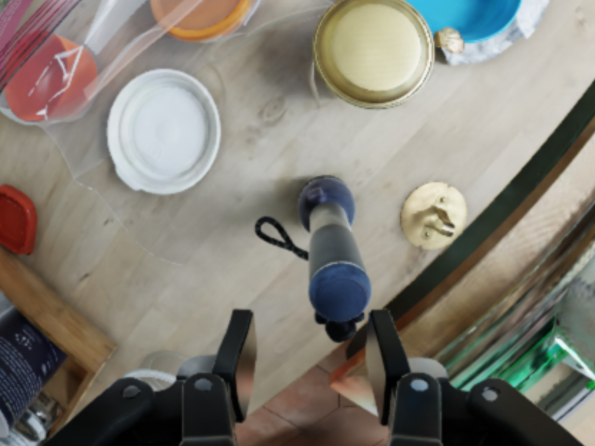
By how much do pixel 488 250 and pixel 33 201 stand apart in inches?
18.61

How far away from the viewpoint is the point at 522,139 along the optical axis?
0.878 feet

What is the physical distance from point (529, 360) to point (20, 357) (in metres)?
0.54

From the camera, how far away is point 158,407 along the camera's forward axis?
0.276ft

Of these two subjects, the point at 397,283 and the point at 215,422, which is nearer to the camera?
the point at 215,422

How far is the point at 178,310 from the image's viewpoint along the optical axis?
331 millimetres

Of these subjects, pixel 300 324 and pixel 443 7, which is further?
pixel 300 324

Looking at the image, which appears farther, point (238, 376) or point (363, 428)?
point (363, 428)

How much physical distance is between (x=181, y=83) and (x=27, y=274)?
0.26 m

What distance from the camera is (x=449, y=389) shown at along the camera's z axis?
0.291 feet

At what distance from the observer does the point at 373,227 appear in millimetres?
297

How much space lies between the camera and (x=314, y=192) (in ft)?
0.80

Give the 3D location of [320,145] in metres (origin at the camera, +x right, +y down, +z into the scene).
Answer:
(0.018, -0.059, 0.278)

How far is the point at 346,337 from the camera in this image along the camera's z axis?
0.15m

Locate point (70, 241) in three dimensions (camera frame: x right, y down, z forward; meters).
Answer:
(-0.222, 0.021, 0.314)

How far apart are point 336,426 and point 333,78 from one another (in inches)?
68.40

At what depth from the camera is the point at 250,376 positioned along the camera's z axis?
0.12 metres
